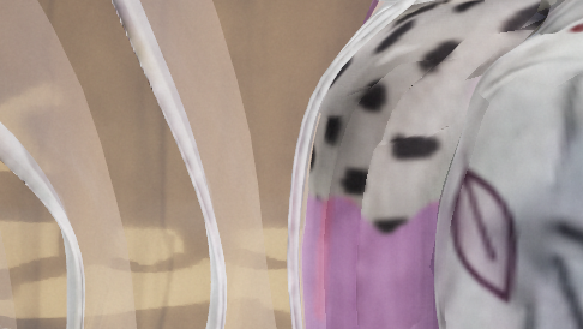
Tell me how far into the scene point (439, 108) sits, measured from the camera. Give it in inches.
about 4.2 in
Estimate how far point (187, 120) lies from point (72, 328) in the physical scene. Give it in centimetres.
about 4.2 cm
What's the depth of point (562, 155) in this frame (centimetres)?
about 9.5 cm
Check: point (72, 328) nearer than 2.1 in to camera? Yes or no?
no
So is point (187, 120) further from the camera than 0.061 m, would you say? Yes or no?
yes
